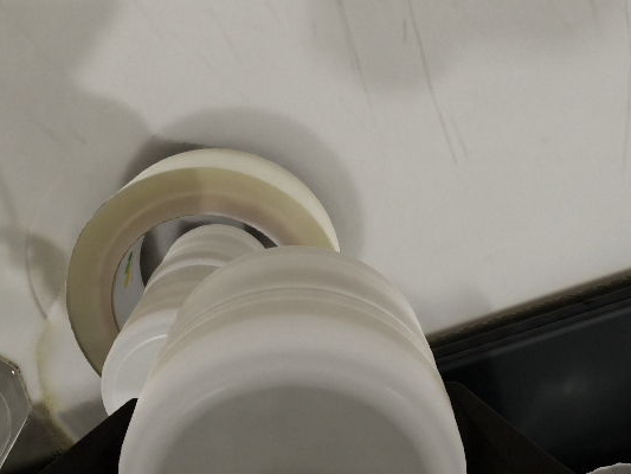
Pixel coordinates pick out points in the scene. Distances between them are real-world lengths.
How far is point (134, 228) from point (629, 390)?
24.1 centimetres

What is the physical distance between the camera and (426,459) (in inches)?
3.41

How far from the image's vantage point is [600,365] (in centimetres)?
29.0

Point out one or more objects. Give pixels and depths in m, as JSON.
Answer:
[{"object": "clear packing tape roll", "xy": [108, 292], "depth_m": 0.245}, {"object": "white cup", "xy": [199, 270], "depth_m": 0.228}]

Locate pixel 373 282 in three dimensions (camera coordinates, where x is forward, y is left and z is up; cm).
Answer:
(11.1, -1.0, -0.8)

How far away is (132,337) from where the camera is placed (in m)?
0.190

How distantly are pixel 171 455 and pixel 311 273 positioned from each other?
36 mm

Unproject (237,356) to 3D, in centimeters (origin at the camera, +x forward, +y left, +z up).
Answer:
(8.3, 1.1, -1.6)

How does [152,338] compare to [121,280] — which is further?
[121,280]

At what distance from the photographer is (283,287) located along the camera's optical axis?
0.098 meters

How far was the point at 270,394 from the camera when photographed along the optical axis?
83 millimetres

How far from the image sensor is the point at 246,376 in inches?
3.24

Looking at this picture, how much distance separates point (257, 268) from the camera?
0.355 ft

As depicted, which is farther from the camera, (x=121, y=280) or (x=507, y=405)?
(x=507, y=405)

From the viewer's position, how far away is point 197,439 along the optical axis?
0.085m

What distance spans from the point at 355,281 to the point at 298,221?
0.134m

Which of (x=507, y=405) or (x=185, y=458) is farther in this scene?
(x=507, y=405)

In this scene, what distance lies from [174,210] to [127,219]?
0.019 meters
